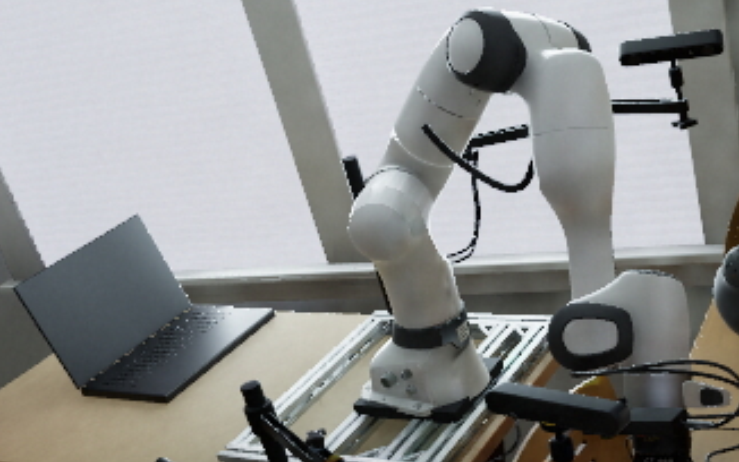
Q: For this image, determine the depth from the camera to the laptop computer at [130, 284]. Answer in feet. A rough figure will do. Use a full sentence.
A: In this image, the depth of the laptop computer at [130, 284] is roughly 8 feet.
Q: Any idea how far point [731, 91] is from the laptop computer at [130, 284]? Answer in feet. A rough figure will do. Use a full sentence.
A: The straight-line distance between point [731, 91] and the laptop computer at [130, 284] is 4 feet.
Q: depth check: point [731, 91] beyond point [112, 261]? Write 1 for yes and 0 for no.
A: 0
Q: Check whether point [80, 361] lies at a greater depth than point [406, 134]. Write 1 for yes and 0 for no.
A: 1
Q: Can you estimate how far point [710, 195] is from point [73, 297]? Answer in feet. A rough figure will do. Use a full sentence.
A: Point [710, 195] lies at a distance from point [73, 297] of about 4 feet.
